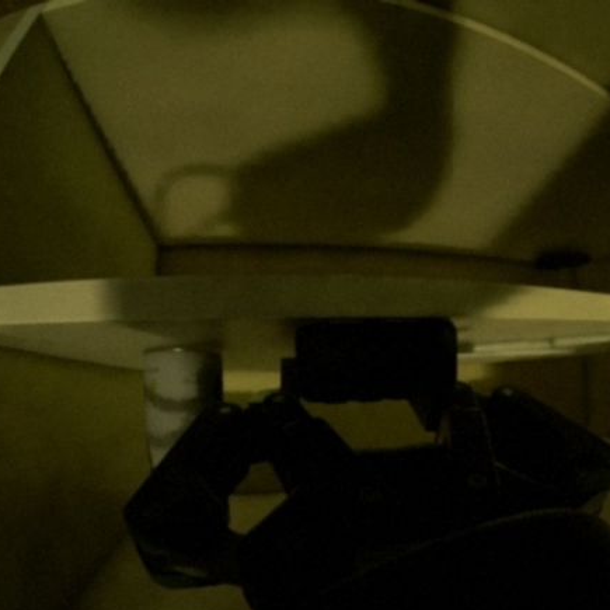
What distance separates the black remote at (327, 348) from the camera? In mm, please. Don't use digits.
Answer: One hundred eight millimetres
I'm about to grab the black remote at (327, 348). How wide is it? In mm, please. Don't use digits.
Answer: Twenty-five millimetres
